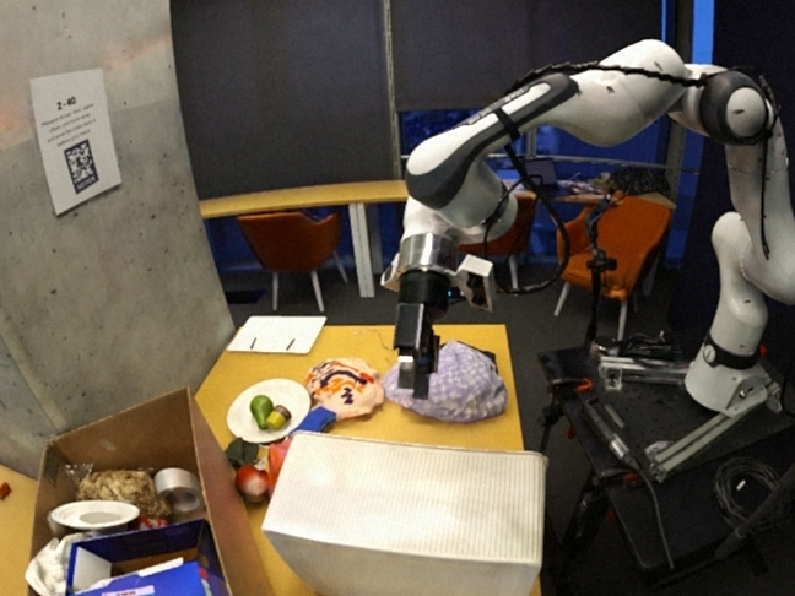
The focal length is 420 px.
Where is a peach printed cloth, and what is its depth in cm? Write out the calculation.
Location: (336, 382)
Edge pixels: (312, 398), (380, 376)
Span in pixels = √((380 − 312)² + (398 − 376)²) = 71 px
True span ≈ 18.3 cm
Distance from the camera = focal length × true span / span in pixels = 420 × 18.3 / 71 = 108.3 cm
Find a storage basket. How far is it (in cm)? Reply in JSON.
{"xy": [491, 538], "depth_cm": 44.5}
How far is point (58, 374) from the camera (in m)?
0.56
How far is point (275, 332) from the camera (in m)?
1.30
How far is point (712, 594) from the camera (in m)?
1.11
